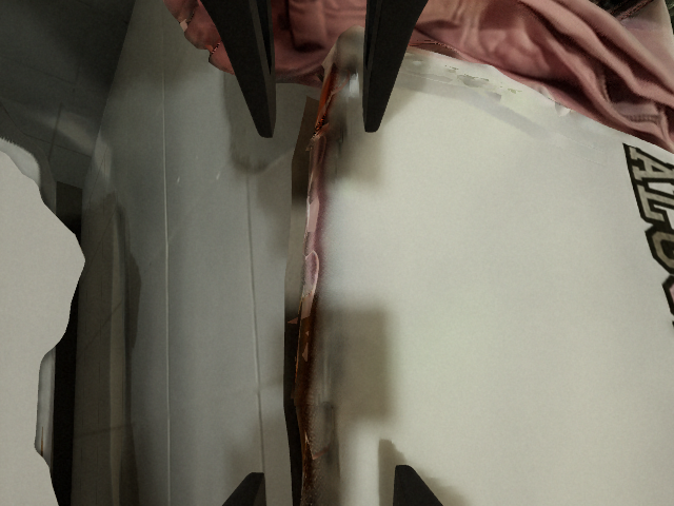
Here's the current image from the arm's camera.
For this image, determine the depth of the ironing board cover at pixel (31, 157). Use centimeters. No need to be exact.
45 cm
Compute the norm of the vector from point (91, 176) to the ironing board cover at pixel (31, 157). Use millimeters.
814 mm
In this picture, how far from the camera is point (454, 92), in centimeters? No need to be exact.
18 cm
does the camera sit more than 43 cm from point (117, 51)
Yes
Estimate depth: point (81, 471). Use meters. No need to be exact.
1.02 m
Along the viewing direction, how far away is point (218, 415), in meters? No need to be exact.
0.37 m
